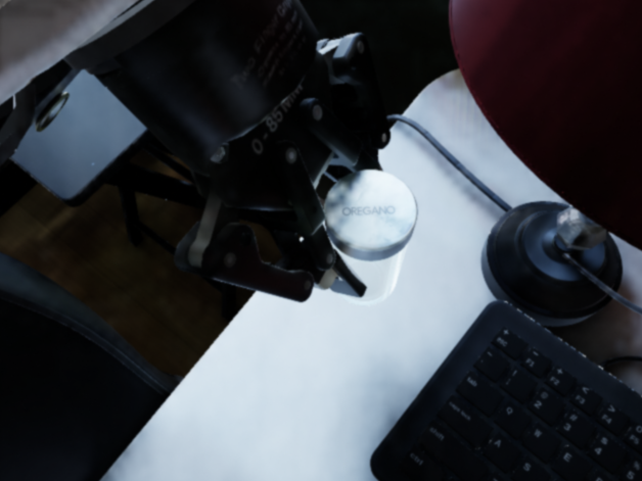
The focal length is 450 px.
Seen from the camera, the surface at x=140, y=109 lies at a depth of 5.9 inches.
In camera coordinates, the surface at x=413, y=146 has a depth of 15.1 inches.
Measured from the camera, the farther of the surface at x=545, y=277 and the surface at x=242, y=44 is the surface at x=545, y=277.
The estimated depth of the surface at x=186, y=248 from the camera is 7.0 inches.
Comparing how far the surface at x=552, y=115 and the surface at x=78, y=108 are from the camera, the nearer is the surface at x=552, y=115.
